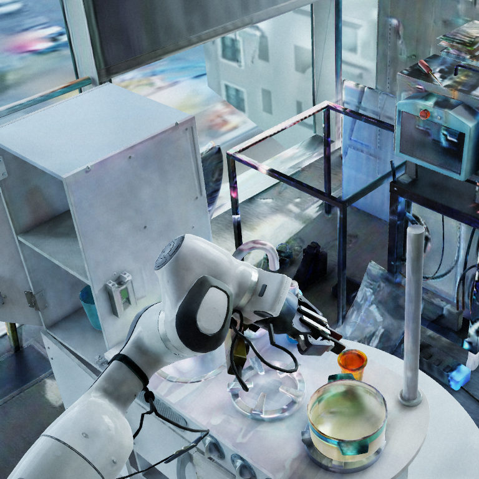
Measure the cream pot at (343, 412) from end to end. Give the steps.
Actual span ≈ 14.8 cm
Edge pixels: (347, 372), (347, 461)
Apparent span = 461 − 372 = 89 px
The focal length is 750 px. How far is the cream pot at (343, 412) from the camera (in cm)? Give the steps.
Distance from the camera = focal length × actual span ÷ apparent span = 750 × 14.8 ÷ 89 = 124.7 cm
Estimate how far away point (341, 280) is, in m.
3.050
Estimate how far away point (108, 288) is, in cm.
134.9
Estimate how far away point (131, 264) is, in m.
1.382
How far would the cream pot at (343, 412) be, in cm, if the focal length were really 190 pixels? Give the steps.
Distance from the camera = focal length × actual span ÷ apparent span = 190 × 14.8 ÷ 89 = 31.6 cm
